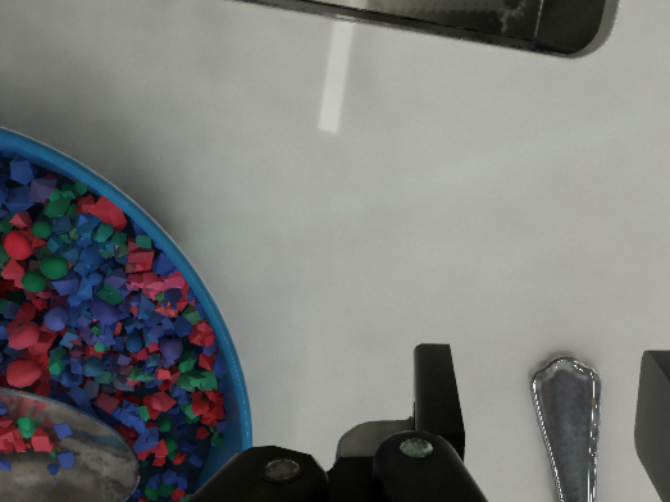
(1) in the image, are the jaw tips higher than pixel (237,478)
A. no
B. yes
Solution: B
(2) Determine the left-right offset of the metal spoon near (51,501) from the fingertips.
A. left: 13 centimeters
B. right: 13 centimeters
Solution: A
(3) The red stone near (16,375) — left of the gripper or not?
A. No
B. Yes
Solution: B
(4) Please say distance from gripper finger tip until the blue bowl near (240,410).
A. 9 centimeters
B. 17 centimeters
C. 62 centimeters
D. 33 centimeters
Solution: A
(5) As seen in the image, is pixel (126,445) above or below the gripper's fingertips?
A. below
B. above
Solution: A
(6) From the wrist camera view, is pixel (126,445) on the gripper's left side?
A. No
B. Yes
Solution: B
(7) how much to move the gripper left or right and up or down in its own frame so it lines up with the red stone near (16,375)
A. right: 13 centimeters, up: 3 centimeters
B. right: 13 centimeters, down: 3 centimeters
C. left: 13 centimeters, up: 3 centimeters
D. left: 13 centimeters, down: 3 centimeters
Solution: D
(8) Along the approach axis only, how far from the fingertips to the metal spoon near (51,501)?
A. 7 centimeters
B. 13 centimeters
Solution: A
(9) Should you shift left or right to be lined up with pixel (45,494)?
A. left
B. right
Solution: A
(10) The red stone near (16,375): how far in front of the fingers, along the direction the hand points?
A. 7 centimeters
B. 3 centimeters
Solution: A
